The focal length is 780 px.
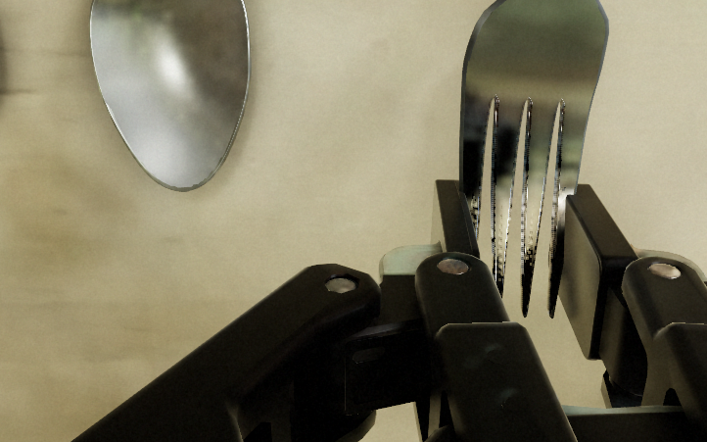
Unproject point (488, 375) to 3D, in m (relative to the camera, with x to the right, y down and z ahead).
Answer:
(0.016, 0.018, 0.092)

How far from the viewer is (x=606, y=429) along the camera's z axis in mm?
94

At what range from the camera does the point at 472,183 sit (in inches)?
6.19

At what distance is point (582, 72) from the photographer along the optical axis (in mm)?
153

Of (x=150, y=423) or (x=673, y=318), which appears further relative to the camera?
(x=673, y=318)

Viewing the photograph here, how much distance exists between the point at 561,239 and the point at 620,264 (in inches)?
1.05

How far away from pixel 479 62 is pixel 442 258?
4.5 cm

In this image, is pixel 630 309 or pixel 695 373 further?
pixel 630 309

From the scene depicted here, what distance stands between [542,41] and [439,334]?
0.071 meters

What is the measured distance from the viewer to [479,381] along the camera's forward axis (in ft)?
0.300

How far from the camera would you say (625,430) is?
94mm

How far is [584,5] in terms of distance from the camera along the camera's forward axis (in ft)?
0.468

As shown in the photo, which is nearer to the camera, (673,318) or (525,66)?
(673,318)

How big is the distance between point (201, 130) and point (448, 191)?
7.8 cm

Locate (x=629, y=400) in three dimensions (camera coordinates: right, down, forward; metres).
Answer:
(0.046, 0.030, 0.130)

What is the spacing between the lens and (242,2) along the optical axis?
0.197m

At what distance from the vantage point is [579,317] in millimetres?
147
